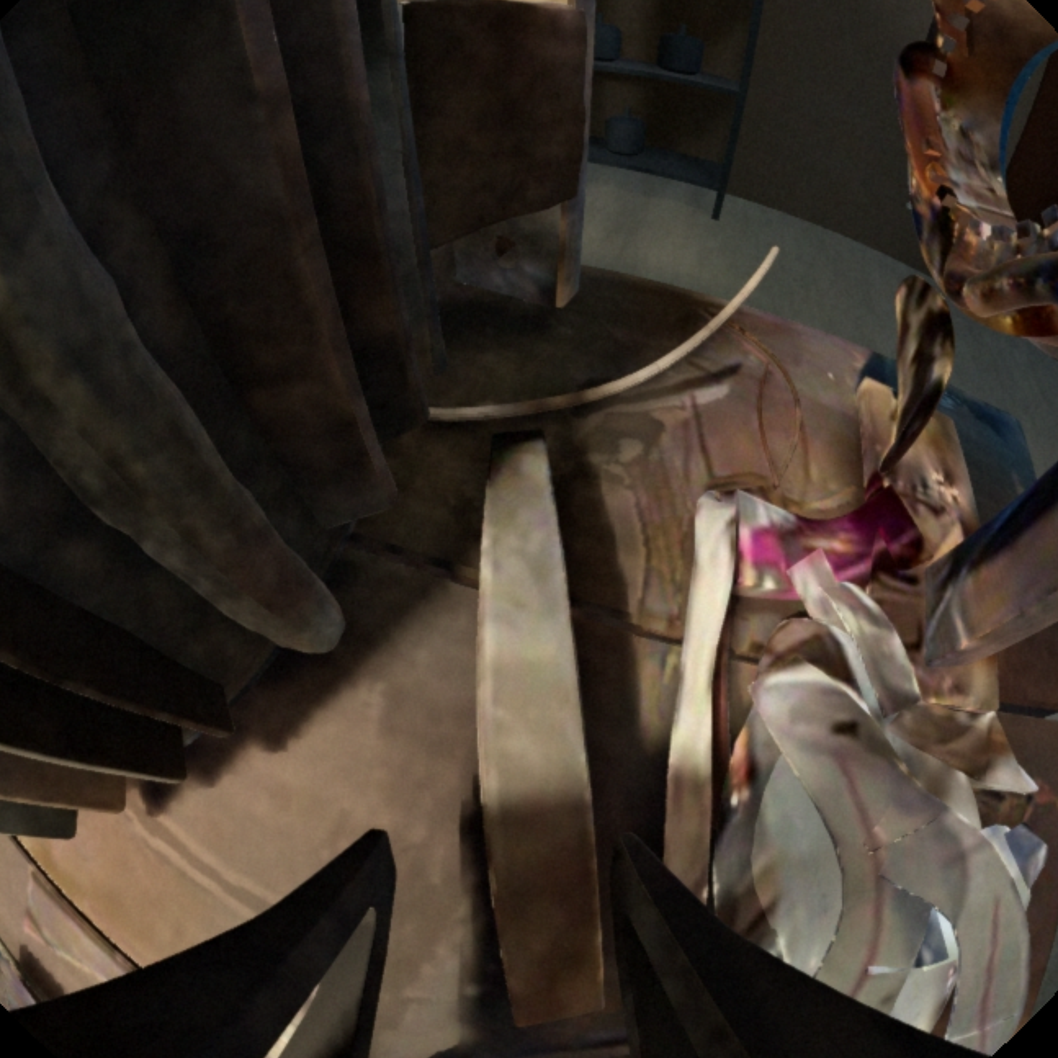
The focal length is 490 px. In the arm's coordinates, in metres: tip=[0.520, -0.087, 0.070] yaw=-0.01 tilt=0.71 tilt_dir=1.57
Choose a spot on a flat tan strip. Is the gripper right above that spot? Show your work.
Flat tan strip: pixel (530, 710)
Where the gripper would land: (502, 855)
Gap right in the image ≈ 0.006 m
Gap up in the image ≈ 0.028 m
Image right, in the arm's axes = (cos(yaw), sin(yaw)) = (cos(-0.01), sin(-0.01)) = (1.000, -0.010)
Image up, in the arm's axes = (-sin(yaw), cos(yaw)) = (0.010, 1.000)
Move = gap right * image right + gap up * image up = 0.006 * (1.000, -0.010) + 0.028 * (0.010, 1.000) = (0.006, 0.028) m
Target = tip + move = (0.520, -0.087) + (0.006, 0.028) = (0.526, -0.059) m
Distance to move = sqrt(0.006^2 + 0.028^2) = 0.029 m
Lined up (within 0.02 m)? 0.029 >= 0.02, so no
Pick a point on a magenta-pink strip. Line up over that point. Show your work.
Magenta-pink strip: pixel (762, 558)
Where the gripper would land: (502, 855)
Gap right in the image ≈ 0.067 m
Gap up in the image ≈ 0.067 m
Image right, in the arm's axes = (cos(yaw), sin(yaw)) = (cos(-0.01), sin(-0.01)) = (1.000, -0.010)
Image up, in the arm's axes = (-sin(yaw), cos(yaw)) = (0.010, 1.000)
Move = gap right * image right + gap up * image up = 0.067 * (1.000, -0.010) + 0.067 * (0.010, 1.000) = (0.068, 0.066) m
Target = tip + move = (0.520, -0.087) + (0.068, 0.066) = (0.588, -0.021) m
Distance to move = sqrt(0.068^2 + 0.066^2) = 0.095 m
Lined up before the move (within 0.02 m)? 0.095 >= 0.02, so no
